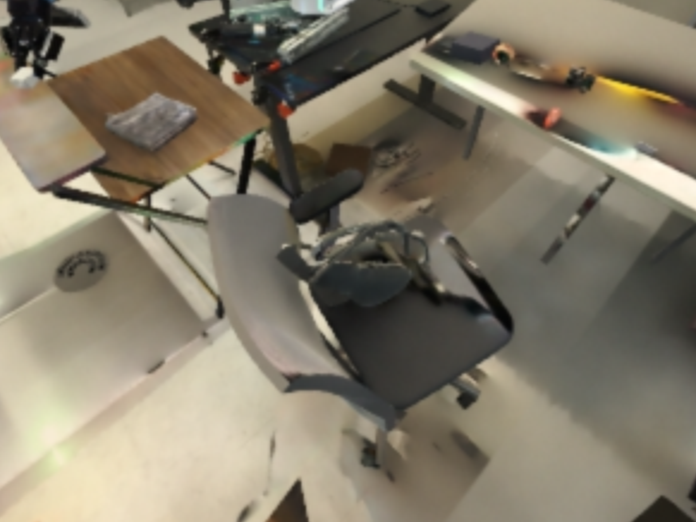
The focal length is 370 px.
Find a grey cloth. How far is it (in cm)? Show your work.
Pixel: (151, 118)
Edges: (121, 136), (191, 107)
Size in pixels = sqrt((191 - 121)^2 + (136 - 107)^2) = 76 px
Physical size: about 19.0 cm
Distance from the camera = focal length * physical size / size in pixels = 370 * 19.0 / 76 = 92.5 cm
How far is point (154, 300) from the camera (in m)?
1.520
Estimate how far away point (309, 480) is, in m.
1.191
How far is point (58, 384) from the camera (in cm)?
133.7
